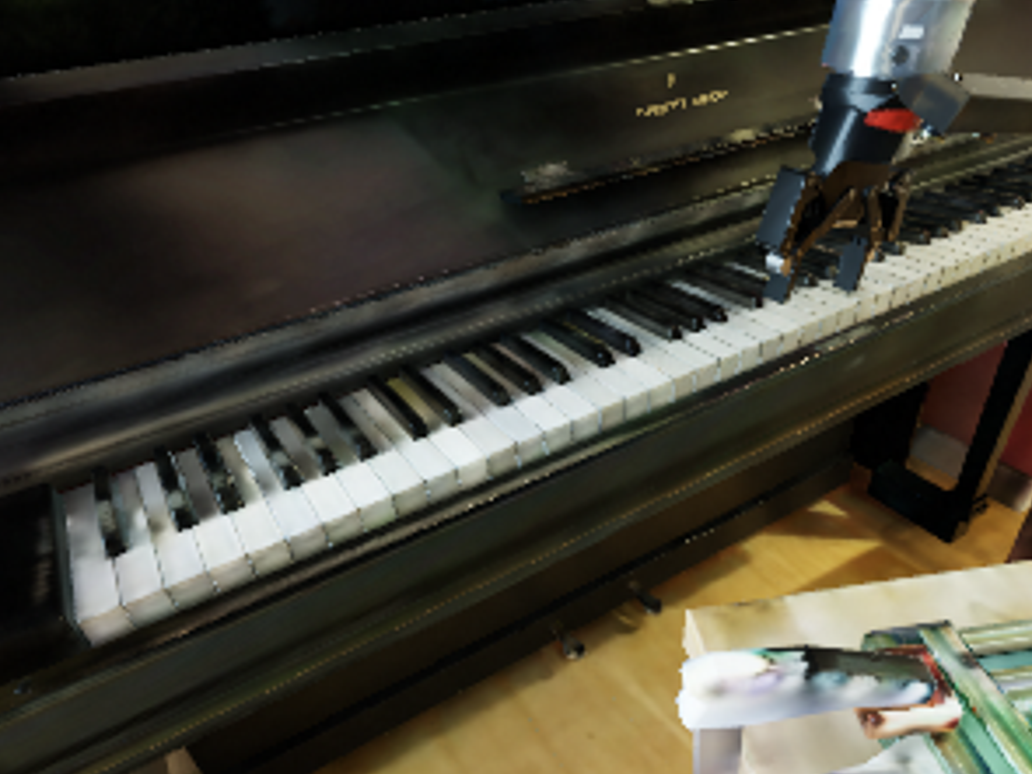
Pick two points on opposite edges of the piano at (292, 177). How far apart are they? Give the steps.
True size ≈ 19.6 cm
Endpoints: (274, 42), (312, 318)
Size in pixels = √((312 − 274)² + (318 − 42)²) = 279 px
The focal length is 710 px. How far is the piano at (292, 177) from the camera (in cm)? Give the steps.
Distance = focal length × true size ÷ size in pixels = 710 × 19.6 ÷ 279 = 49.9 cm
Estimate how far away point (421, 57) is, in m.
0.559
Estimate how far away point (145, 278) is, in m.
0.490
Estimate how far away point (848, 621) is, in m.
0.366
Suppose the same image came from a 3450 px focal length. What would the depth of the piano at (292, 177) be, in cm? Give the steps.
Distance = focal length × true size ÷ size in pixels = 3450 × 19.6 ÷ 279 = 242.4 cm
